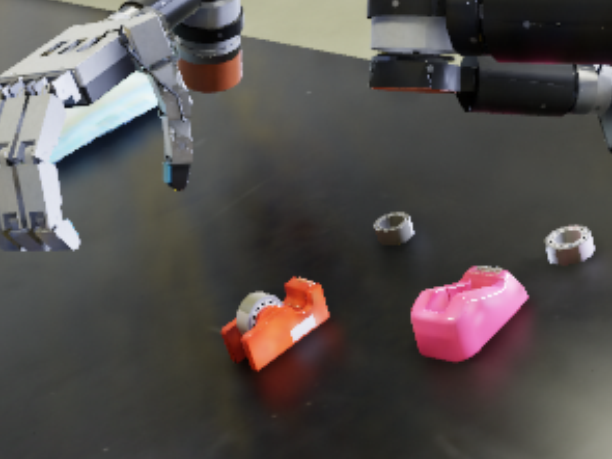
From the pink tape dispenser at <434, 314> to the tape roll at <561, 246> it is 0.16 m.
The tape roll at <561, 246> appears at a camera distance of 1.37 m.
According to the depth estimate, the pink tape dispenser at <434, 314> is 1.28 m from the camera.
